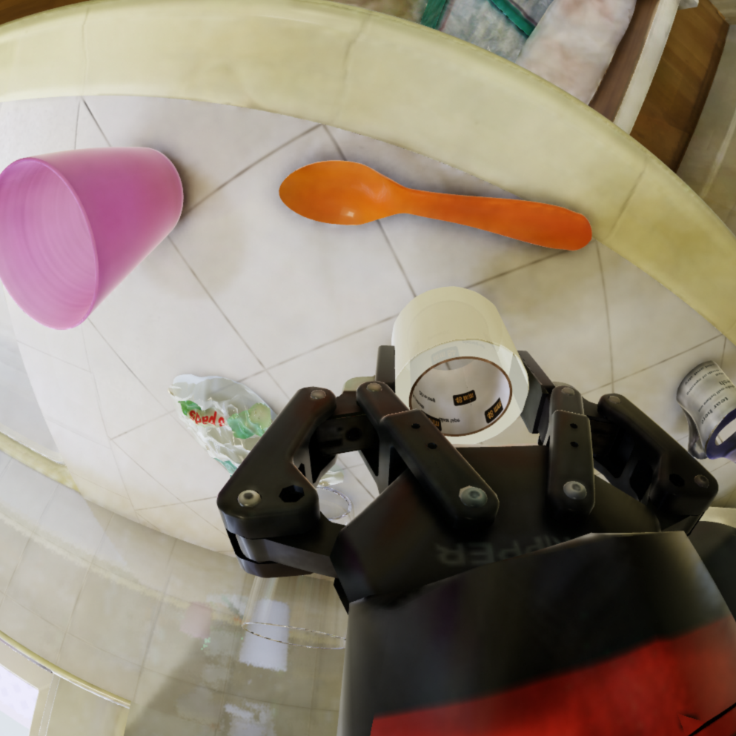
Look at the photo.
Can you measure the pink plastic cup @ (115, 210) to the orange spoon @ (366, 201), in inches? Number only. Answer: 4.4
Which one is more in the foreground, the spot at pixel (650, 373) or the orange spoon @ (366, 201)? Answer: orange spoon @ (366, 201)
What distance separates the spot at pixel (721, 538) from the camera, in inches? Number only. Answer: 10.2
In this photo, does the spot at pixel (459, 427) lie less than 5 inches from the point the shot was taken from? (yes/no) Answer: No.
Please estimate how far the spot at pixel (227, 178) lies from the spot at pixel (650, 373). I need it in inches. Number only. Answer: 11.9
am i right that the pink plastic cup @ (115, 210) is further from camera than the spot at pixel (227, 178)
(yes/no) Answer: No.
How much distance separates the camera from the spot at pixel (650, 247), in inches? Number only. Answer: 6.3
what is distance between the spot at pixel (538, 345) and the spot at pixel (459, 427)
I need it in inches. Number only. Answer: 3.5
